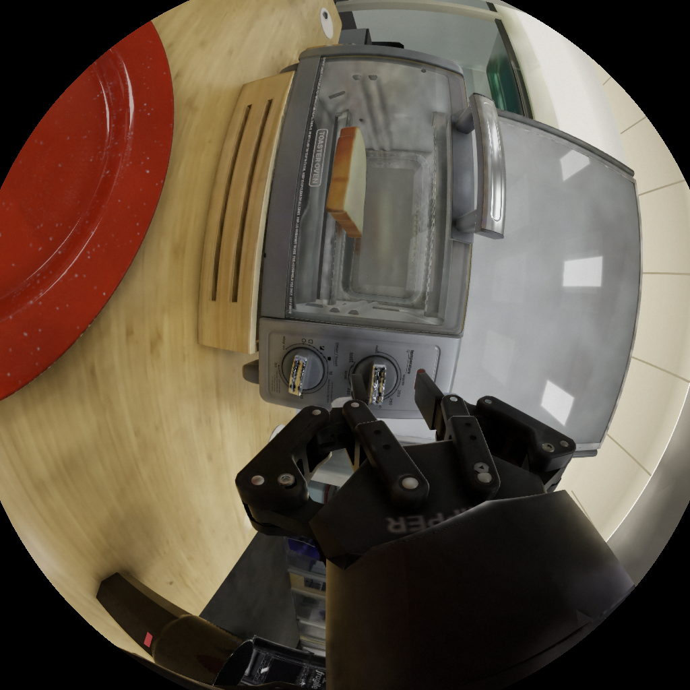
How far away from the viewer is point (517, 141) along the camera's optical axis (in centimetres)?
47.3

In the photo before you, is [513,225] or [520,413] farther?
[513,225]

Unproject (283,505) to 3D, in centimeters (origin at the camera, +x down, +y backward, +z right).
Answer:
(5.1, -7.0, -2.0)

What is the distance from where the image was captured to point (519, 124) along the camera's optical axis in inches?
17.66

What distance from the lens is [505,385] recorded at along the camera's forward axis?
0.63 meters

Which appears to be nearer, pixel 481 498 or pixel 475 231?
pixel 481 498

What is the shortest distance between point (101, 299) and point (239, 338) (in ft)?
0.41

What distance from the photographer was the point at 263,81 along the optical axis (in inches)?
6.58

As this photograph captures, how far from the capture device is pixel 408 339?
0.676 feet

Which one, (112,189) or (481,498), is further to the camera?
(112,189)

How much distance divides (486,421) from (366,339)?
11.5cm

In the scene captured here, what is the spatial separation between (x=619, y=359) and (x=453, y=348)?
884 millimetres

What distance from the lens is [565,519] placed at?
0.094ft

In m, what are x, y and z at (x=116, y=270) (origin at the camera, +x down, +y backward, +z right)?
(-0.046, -0.112, -0.140)

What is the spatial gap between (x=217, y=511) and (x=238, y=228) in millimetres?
341

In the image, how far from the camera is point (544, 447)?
0.08 meters

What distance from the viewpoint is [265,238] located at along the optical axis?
0.22 m
